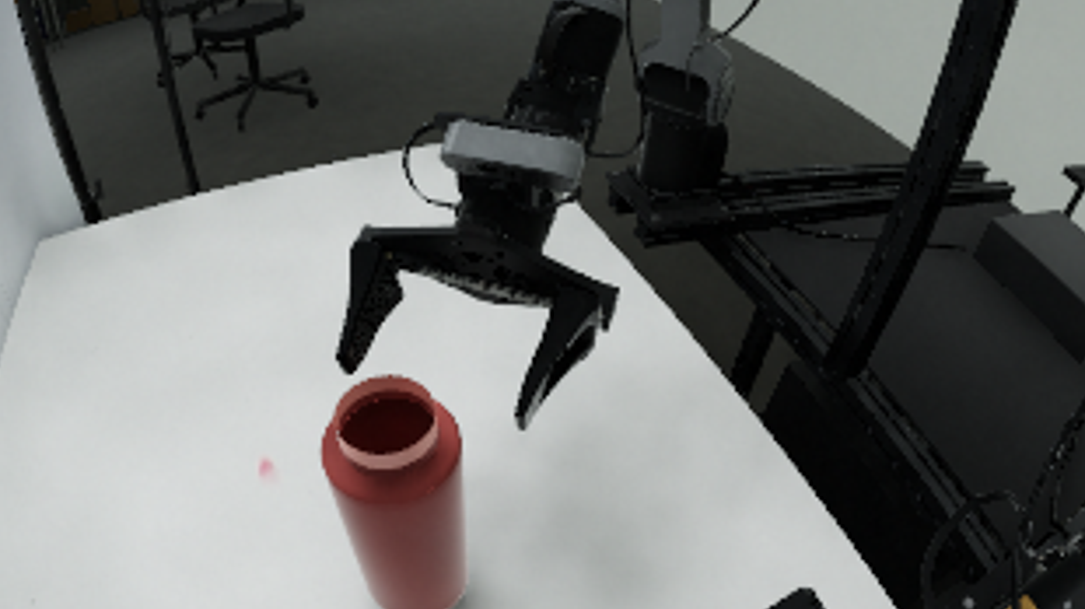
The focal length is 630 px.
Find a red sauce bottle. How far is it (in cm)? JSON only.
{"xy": [404, 442], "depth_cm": 35.6}
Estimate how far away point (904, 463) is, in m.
0.499
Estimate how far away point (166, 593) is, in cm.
37.8
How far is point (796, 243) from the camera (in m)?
0.717
